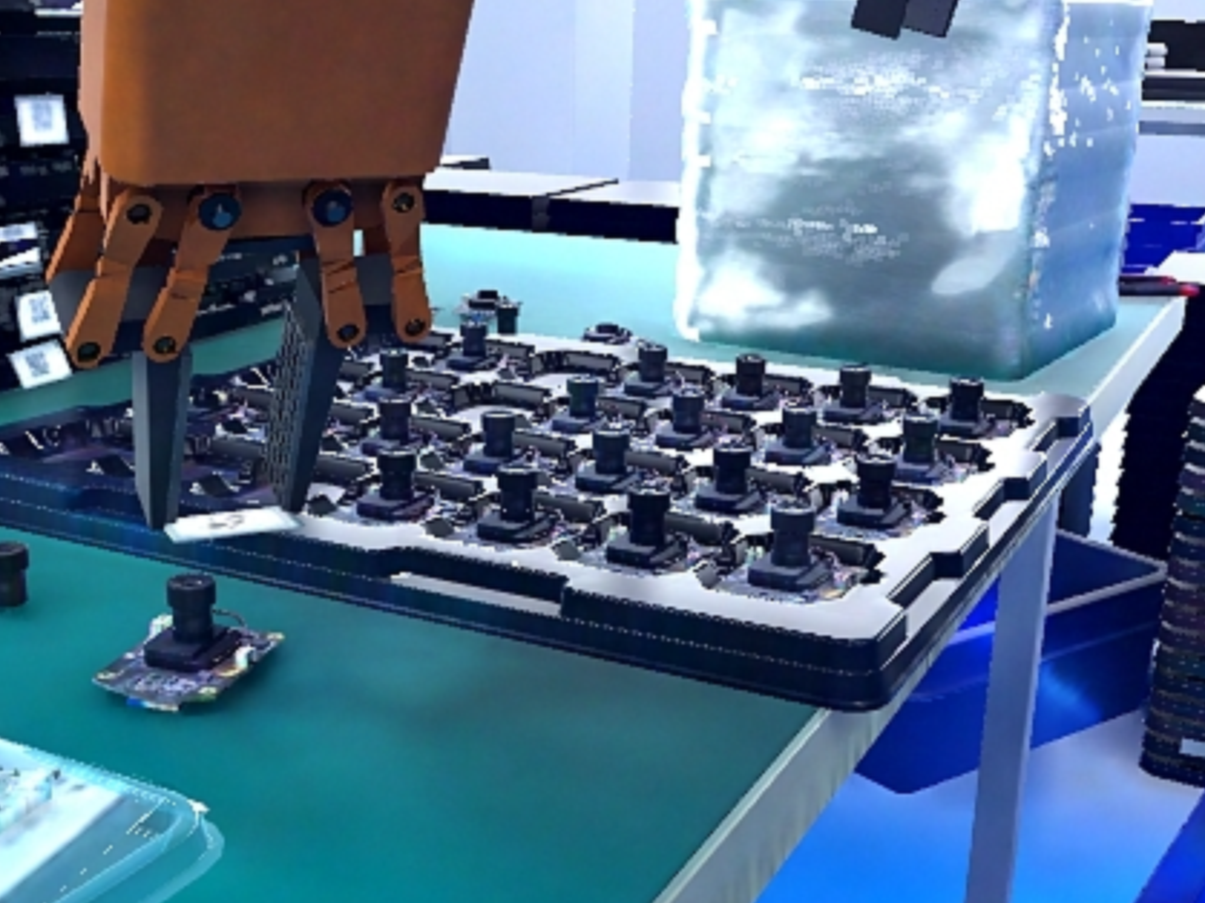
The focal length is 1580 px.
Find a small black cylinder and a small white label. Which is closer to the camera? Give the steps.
Small black cylinder: at (4, 585), depth ≈ 51.3 cm
Small white label: at (228, 521), depth ≈ 46.0 cm
Compare the depths: 46.0 < 51.3
Closer to the camera: small white label
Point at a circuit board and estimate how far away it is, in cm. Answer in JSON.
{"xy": [176, 674], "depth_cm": 45.7}
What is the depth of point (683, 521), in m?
0.57
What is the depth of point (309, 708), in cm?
44.7
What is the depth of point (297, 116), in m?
0.36
